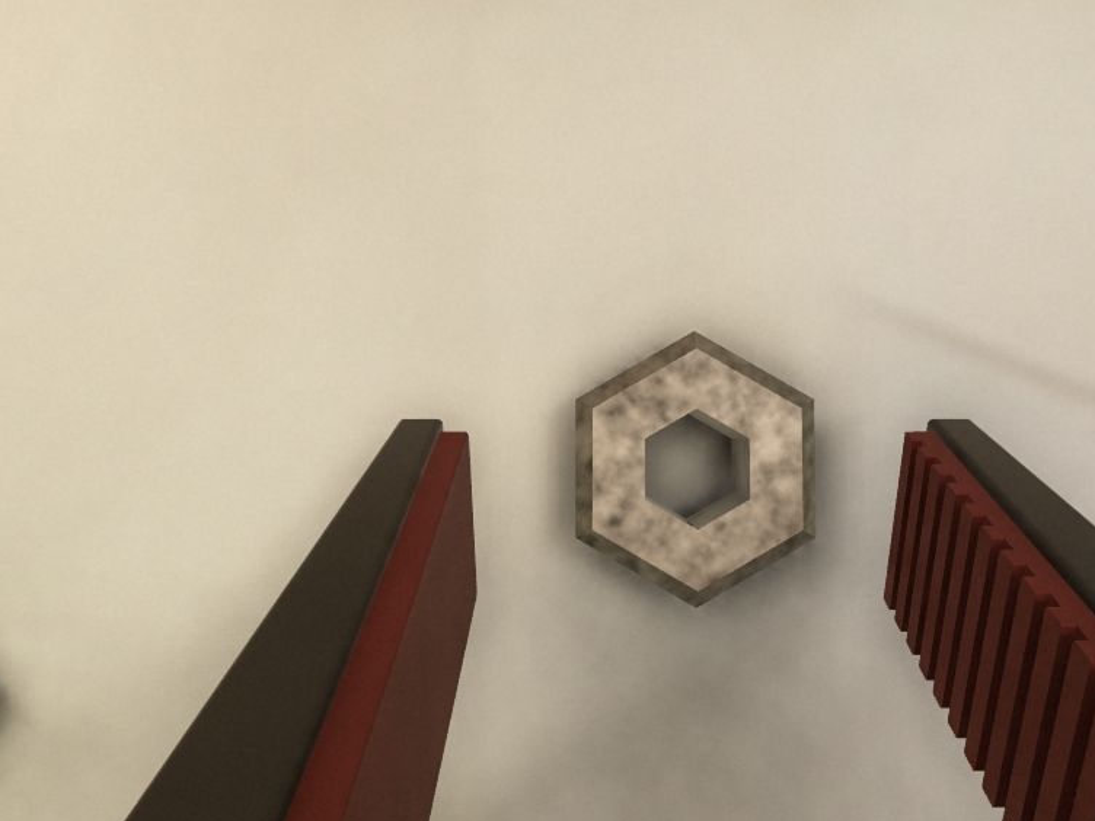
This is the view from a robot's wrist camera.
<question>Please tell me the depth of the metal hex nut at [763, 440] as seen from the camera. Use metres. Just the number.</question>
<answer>0.113</answer>
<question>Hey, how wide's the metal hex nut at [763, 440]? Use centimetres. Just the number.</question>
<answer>3.0</answer>
